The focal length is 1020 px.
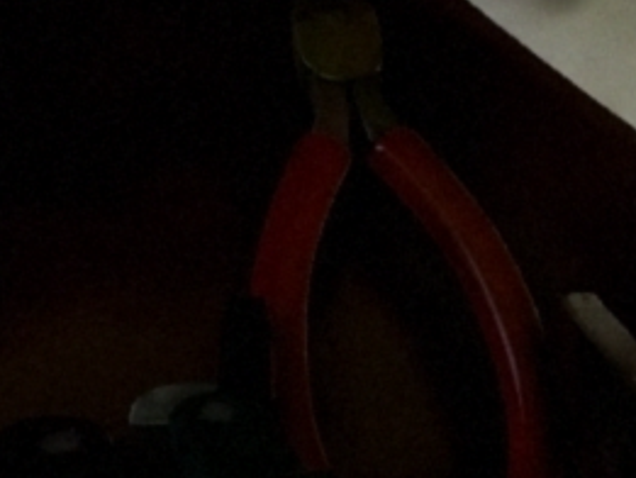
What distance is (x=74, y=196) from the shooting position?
0.21 meters

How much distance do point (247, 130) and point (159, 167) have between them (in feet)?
0.07

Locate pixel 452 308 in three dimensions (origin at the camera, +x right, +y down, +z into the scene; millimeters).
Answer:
(26, 14, 202)

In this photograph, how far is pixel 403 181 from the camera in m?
0.19

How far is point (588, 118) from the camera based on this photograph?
23.1cm

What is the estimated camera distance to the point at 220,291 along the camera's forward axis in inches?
7.88

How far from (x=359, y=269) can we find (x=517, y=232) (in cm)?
3.5

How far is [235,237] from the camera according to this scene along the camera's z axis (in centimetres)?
20.7

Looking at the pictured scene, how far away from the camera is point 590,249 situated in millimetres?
212

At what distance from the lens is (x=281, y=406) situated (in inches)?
6.35

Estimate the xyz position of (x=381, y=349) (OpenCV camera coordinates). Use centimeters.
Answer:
(1.2, 2.1, 19.6)

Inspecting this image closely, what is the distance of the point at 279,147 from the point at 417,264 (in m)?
0.04

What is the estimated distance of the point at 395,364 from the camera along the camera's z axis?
0.19 metres

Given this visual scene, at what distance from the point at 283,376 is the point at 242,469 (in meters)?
0.06

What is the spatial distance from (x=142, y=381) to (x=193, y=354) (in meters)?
0.01

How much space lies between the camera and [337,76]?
0.20 metres

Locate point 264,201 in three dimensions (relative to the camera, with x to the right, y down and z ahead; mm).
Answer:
(-11, -8, 213)

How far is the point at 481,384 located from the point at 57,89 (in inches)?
4.44
